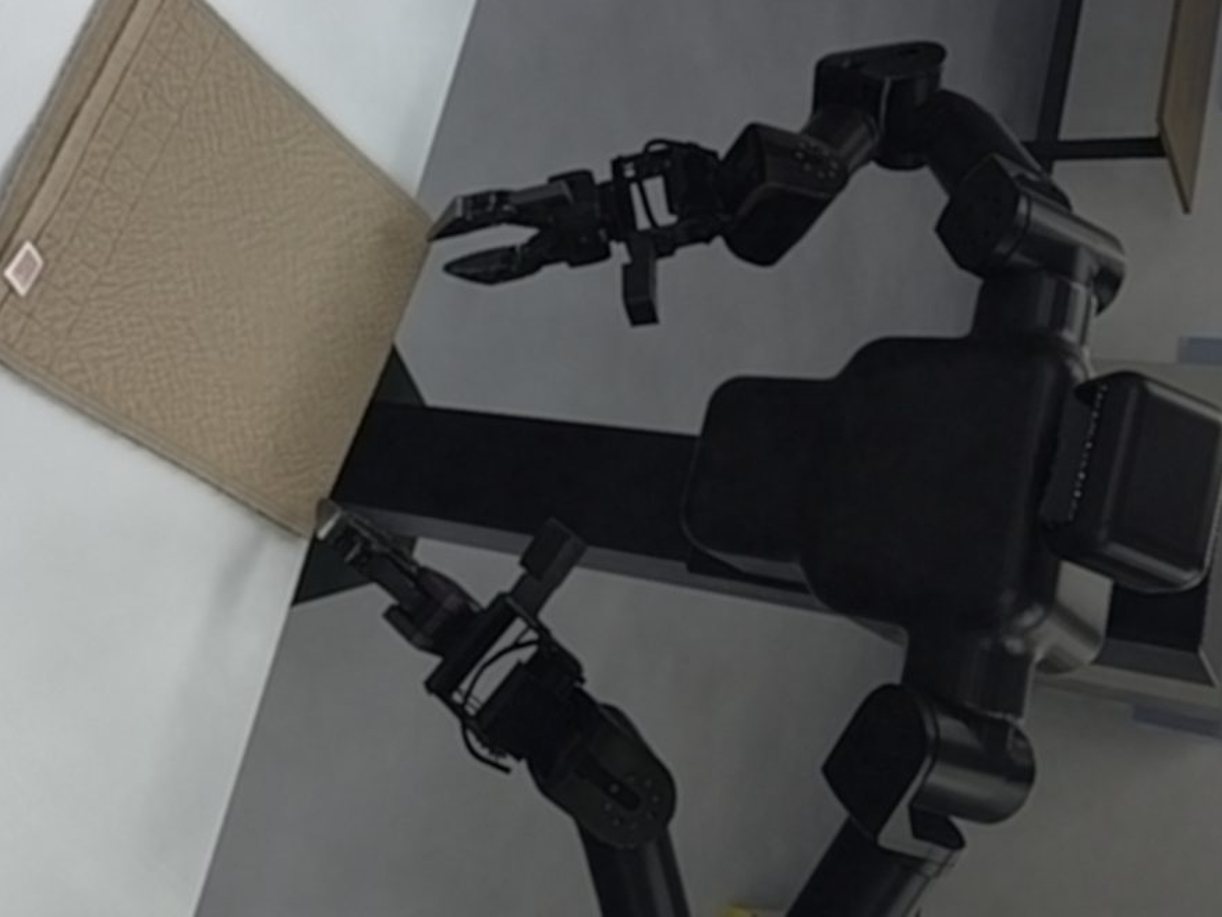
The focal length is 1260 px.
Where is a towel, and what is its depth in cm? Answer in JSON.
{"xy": [166, 190], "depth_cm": 98.4}
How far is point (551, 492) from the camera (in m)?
1.499
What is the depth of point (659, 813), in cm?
96.9
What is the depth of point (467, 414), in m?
1.613
